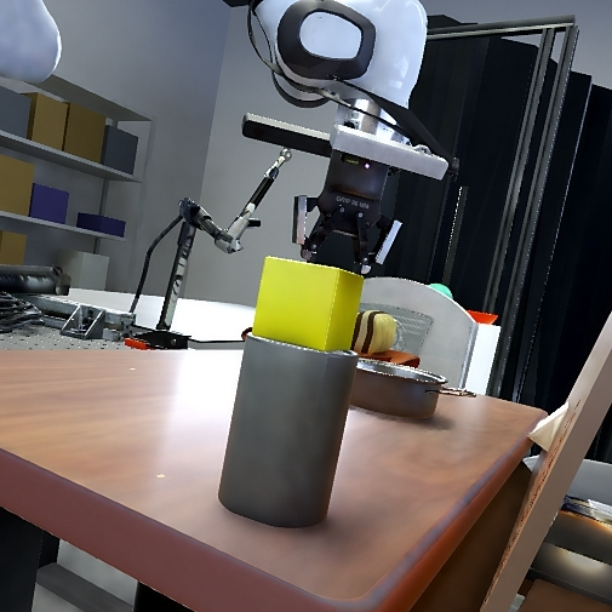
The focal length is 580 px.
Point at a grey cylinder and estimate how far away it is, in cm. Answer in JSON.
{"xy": [299, 416], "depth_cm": 19.8}
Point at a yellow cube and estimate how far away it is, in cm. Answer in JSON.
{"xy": [287, 295], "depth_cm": 20.1}
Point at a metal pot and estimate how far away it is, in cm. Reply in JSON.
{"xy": [384, 398], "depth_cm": 44.5}
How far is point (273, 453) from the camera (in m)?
0.20
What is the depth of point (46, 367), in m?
0.39
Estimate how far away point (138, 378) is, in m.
0.41
